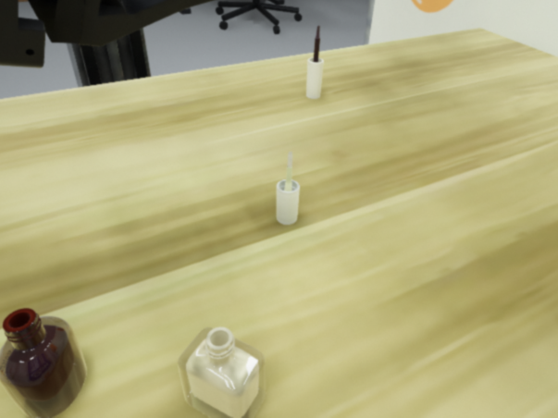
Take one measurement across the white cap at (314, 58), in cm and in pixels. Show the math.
Physical span ≈ 7.2 cm
Endpoints: (313, 98), (316, 29)
Apparent span = √((316 - 313)² + (98 - 29)²) = 69 px
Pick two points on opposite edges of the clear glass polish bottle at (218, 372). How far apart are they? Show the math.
Physical span ≈ 3.7 cm
Endpoints: (179, 372), (265, 372)
Apparent span = 265 - 179 = 86 px
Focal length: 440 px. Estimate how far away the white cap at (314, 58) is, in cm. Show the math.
Distance from the camera = focal length × physical span / apparent span = 440 × 7.2 / 69 = 45.9 cm
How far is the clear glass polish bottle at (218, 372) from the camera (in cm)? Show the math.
Distance from the camera = focal length × physical span / apparent span = 440 × 3.7 / 86 = 18.9 cm
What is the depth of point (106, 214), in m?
0.312
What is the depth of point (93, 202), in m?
0.322
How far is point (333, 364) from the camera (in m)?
0.228
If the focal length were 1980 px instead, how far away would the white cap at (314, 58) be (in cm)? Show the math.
Distance from the camera = focal length × physical span / apparent span = 1980 × 7.2 / 69 = 206.6 cm
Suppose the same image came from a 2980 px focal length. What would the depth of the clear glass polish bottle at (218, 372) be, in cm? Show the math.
Distance from the camera = focal length × physical span / apparent span = 2980 × 3.7 / 86 = 128.2 cm
